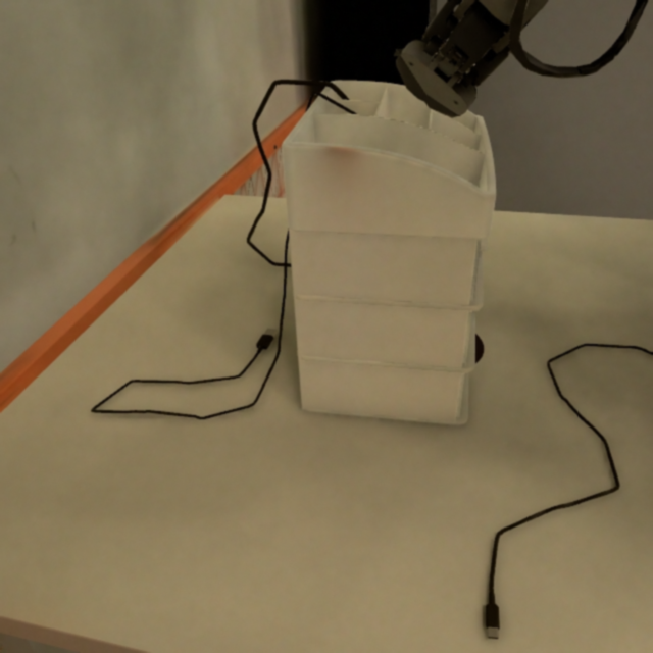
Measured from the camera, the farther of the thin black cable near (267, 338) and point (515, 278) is point (515, 278).
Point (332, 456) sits 21 in from the camera.
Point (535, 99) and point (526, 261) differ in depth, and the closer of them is point (526, 261).
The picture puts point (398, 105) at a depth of 25 in.
